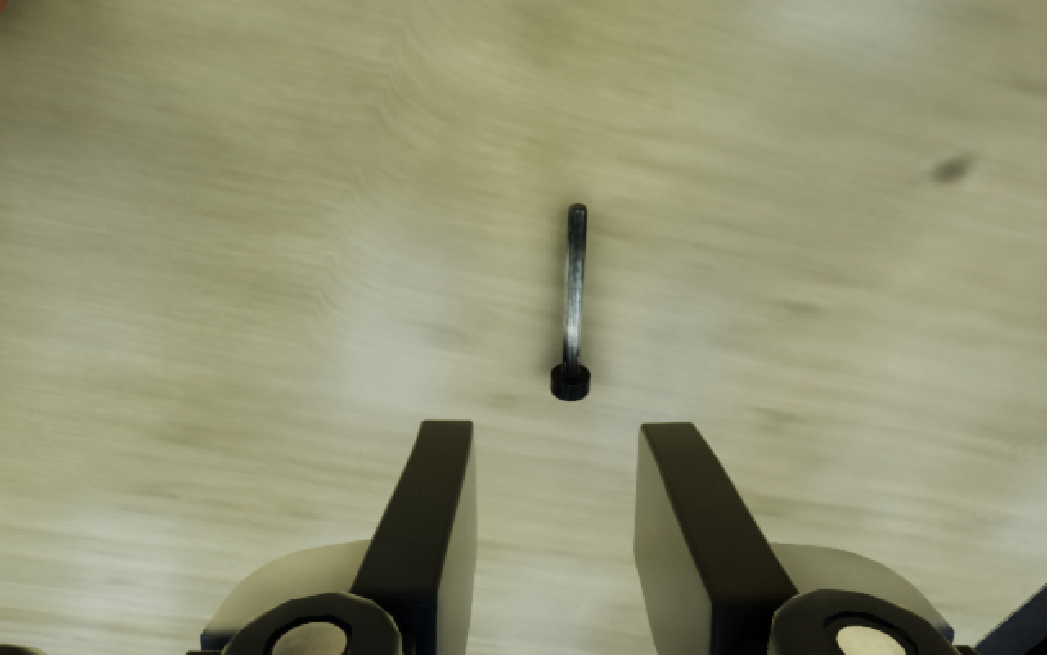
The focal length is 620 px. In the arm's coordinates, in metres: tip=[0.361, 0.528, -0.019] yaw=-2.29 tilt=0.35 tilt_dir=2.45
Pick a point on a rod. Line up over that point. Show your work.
Rod: at (576, 377)
Going straight down, the gripper lands at: (539, 270)
Gap right in the image ≈ 0.009 m
Gap up in the image ≈ -0.025 m
Image right, in the arm's axes = (cos(yaw), sin(yaw)) = (cos(-2.29), sin(-2.29)) = (-0.659, -0.752)
Image up, in the arm's axes = (-sin(yaw), cos(yaw)) = (0.752, -0.659)
Move = gap right × image right + gap up × image up = 0.009 × (-0.659, -0.752) + (-0.025) × (0.752, -0.659) = (-0.025, 0.010) m
Goal = tip + move = (0.361, 0.528) + (-0.025, 0.010) = (0.336, 0.538) m
Length of the move = √((-0.025)² + 0.010²) = 0.027 m
Lined up before the move (within 0.02 m)? 0.027 ≥ 0.02, so no
